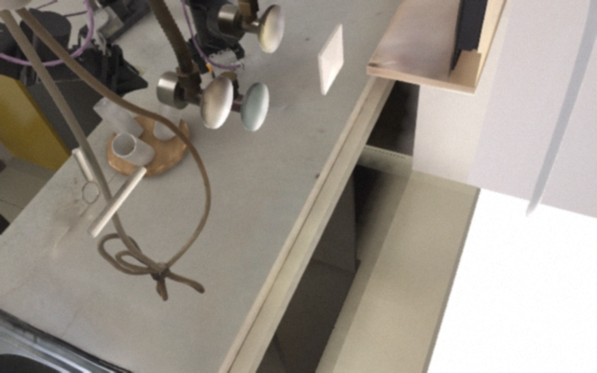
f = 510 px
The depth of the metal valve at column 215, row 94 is fifty-two centimetres.
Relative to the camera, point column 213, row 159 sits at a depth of one hundred twelve centimetres.
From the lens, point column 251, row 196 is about one hundred four centimetres away.
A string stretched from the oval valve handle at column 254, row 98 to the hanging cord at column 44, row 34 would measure twenty-eight centimetres.
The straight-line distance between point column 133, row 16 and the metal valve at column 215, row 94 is one hundred seven centimetres.
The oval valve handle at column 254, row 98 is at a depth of sixty-one centimetres.
